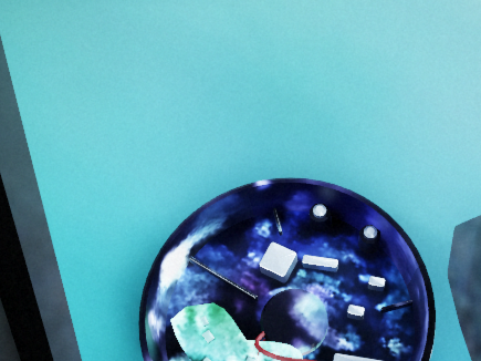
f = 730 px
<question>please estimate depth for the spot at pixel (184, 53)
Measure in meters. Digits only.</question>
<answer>0.178</answer>
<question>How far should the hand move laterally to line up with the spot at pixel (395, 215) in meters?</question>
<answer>0.031 right</answer>
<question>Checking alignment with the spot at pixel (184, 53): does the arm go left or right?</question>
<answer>left</answer>
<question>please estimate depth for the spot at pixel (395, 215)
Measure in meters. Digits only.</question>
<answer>0.167</answer>
